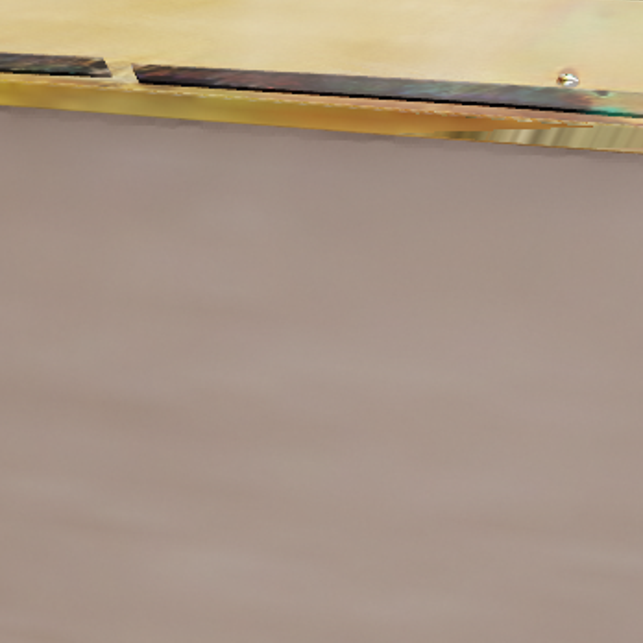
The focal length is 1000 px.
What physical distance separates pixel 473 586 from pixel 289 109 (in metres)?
0.219

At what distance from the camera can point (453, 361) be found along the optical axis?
0.369m

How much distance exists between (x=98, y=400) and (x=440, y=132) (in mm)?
173

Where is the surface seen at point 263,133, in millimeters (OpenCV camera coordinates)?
(-19, -62, 333)

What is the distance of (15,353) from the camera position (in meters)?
0.390

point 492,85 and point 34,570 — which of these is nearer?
point 492,85

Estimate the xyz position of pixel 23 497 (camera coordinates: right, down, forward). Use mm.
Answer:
(-130, 77, 429)

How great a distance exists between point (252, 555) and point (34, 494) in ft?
0.323

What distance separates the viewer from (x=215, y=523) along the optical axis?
423mm

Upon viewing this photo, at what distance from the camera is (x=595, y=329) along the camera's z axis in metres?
0.356

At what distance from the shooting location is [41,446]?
16.25 inches

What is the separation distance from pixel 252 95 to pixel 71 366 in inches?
5.30

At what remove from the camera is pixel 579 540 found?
1.325 ft

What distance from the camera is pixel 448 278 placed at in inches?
13.86

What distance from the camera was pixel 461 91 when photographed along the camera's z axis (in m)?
0.333

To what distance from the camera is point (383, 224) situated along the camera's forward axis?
1.131ft

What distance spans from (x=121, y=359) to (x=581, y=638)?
22.9cm

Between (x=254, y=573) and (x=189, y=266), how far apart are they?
0.151m

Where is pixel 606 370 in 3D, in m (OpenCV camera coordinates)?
(0.102, 0.018, 0.363)

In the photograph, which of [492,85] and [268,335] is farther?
[268,335]

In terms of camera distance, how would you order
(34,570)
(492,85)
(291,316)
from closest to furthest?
(492,85) → (291,316) → (34,570)

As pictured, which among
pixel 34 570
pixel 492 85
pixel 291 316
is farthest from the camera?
pixel 34 570
